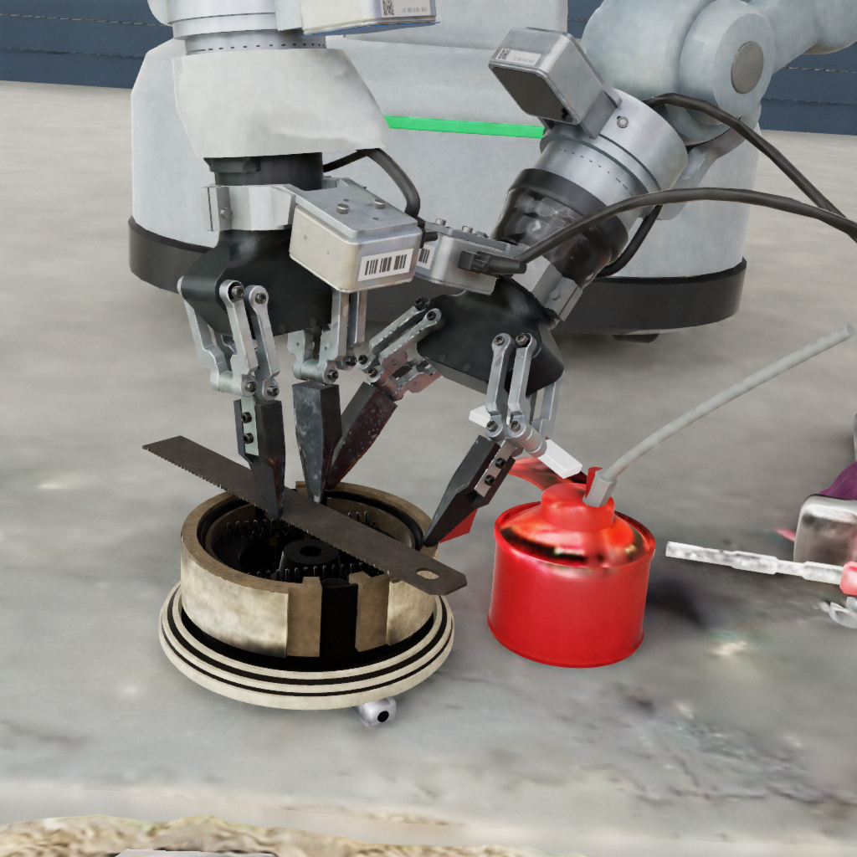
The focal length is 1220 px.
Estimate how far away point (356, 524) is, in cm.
58.2
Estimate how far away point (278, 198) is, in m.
0.519
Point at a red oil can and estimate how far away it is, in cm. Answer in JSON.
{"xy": [582, 568], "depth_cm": 61.3}
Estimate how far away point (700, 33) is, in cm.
61.8
